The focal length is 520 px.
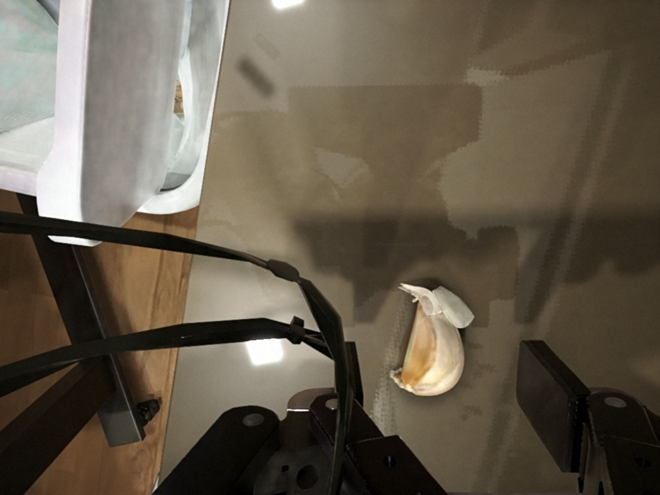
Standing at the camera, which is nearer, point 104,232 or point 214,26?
point 104,232

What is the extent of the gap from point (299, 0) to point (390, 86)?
0.132 ft

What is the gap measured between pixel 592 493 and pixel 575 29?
0.138 m

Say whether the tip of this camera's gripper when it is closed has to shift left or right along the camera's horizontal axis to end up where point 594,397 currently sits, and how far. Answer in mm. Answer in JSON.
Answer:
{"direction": "right", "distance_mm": 28}

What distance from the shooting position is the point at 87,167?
0.936 feet

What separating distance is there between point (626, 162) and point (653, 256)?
0.117ft

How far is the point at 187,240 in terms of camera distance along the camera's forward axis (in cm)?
8.7

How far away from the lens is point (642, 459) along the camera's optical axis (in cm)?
9.1

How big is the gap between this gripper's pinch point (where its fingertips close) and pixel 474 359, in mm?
35

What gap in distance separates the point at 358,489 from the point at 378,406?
114 mm

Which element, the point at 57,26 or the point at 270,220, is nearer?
the point at 270,220

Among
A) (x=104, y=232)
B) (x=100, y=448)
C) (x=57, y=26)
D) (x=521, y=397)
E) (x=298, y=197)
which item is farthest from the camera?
(x=100, y=448)

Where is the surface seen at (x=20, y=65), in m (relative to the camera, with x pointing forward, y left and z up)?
(0.677, 0.407, 0.239)

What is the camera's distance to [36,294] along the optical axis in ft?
3.869

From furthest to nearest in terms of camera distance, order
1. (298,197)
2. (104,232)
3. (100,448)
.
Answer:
(100,448), (298,197), (104,232)

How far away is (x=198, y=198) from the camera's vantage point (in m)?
0.534

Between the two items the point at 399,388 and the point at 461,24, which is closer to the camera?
the point at 461,24

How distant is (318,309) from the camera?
0.095 meters

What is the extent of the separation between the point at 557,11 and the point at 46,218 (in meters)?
0.162

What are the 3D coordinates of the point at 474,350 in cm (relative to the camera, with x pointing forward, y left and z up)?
(19.4, -5.4, -3.9)

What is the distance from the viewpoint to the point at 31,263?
116.2 cm

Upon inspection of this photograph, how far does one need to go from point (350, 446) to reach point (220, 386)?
0.387 ft

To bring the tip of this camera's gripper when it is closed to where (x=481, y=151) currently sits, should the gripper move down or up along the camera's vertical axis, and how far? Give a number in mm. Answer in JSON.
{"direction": "up", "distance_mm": 71}

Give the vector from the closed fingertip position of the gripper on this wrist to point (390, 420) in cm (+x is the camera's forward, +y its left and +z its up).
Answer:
(3.4, 1.0, -3.0)

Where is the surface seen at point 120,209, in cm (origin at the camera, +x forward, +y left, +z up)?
(37.0, 15.1, 2.7)

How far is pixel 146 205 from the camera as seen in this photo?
1.736ft

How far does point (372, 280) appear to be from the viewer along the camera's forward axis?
18.9cm
